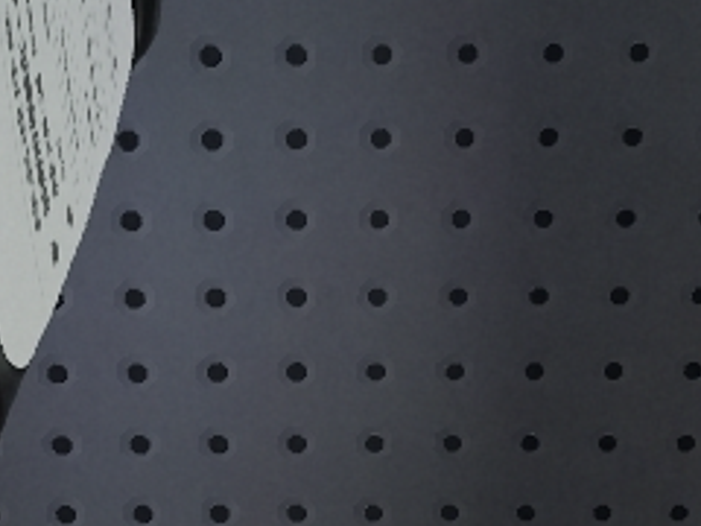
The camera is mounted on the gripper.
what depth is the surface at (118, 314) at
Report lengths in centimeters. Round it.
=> 41 cm
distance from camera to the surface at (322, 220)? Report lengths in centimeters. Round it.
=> 41 cm
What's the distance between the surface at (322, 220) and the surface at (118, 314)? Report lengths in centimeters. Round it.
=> 7 cm
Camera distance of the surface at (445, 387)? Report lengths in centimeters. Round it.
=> 43 cm
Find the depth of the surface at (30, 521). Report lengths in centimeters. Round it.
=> 43 cm
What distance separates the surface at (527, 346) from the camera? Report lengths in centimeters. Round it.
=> 42 cm
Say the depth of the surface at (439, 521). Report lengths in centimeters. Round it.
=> 44 cm
